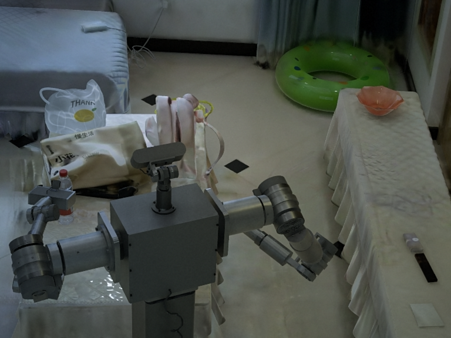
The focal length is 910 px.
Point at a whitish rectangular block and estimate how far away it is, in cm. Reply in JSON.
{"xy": [91, 27], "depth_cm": 493.3}
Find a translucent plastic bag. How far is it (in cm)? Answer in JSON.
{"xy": [69, 103], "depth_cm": 396.6}
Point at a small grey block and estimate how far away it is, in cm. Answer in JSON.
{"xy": [411, 244], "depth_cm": 346.4}
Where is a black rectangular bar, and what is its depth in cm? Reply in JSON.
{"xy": [424, 263], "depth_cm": 338.4}
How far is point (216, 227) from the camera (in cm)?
261.1
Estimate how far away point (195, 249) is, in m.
2.62
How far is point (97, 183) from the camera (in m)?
3.67
